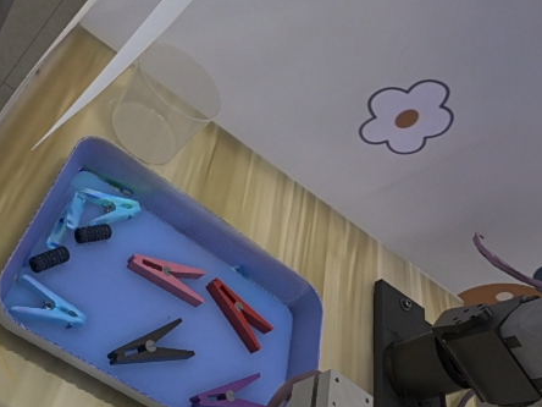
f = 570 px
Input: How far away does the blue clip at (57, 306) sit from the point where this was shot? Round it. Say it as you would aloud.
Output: Fifteen inches.
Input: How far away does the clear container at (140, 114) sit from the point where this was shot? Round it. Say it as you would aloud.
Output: Nineteen inches.
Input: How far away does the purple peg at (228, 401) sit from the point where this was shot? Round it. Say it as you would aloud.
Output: Seventeen inches.
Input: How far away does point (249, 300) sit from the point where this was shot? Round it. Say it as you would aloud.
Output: Twenty-one inches.
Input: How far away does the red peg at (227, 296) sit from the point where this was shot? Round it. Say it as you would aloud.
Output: Twenty inches.
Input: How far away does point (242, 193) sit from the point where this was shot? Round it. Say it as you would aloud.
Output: Twenty-four inches.
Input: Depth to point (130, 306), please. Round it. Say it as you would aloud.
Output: Seventeen inches.
